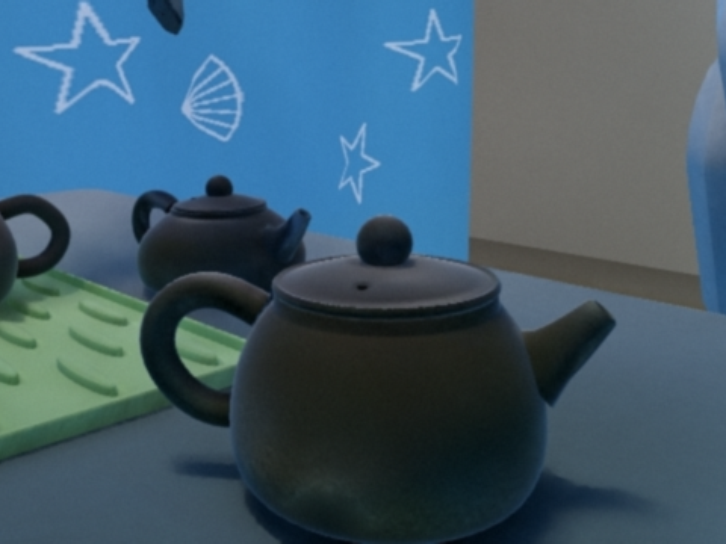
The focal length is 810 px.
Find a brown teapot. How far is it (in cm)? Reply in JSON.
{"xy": [387, 389], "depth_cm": 16.5}
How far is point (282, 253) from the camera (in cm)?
36.6
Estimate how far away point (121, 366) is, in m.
0.291
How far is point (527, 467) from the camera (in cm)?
17.5
